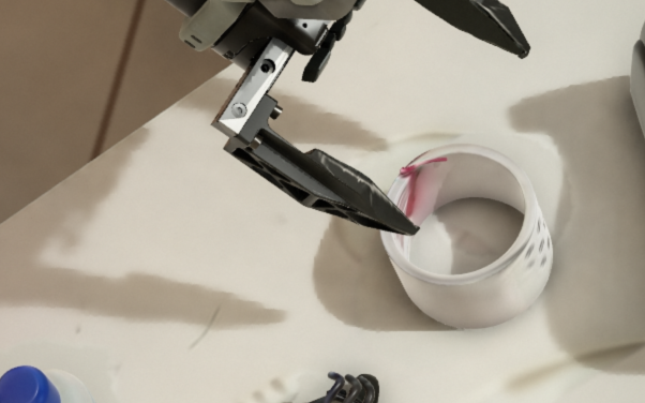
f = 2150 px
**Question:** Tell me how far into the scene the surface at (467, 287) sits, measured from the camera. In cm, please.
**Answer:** 83.4 centimeters

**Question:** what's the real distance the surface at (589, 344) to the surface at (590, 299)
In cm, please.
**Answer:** 2.0 centimeters

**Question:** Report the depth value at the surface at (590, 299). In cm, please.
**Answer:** 85.8 centimeters

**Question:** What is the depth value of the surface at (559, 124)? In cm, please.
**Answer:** 89.8 centimeters

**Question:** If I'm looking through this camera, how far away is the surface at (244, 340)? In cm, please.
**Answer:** 87.8 centimeters

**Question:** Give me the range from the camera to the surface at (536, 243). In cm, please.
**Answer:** 84.4 centimeters

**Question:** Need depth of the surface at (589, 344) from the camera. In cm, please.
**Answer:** 84.9 centimeters

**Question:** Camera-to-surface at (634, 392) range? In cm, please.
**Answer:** 83.5 centimeters

